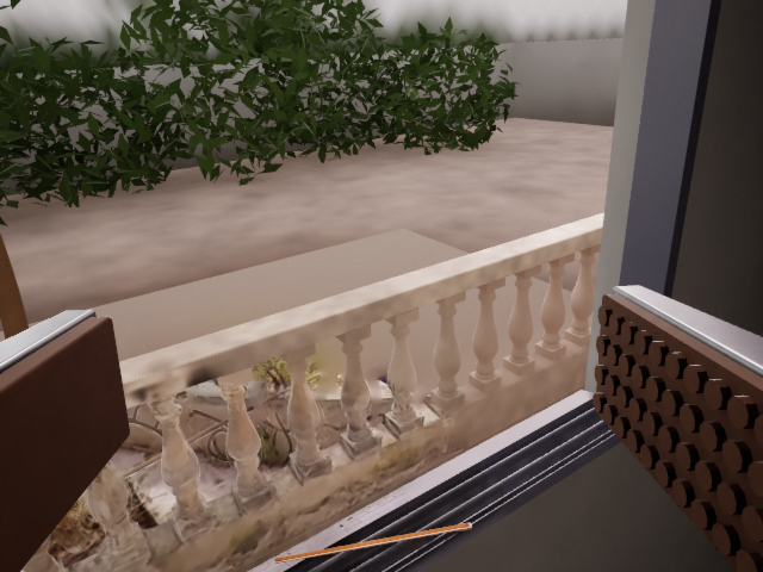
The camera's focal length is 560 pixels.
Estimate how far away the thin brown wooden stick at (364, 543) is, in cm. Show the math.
Actual span ≈ 26.1 cm
Opposite edges: (275, 560), (471, 525)
Apparent span = √((471 − 275)² + (560 − 525)²) = 199 px
Depth = focal length × actual span ÷ apparent span = 560 × 26.1 ÷ 199 = 73.4 cm
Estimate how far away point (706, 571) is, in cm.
143.8
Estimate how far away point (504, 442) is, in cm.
95.3
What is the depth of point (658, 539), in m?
1.179
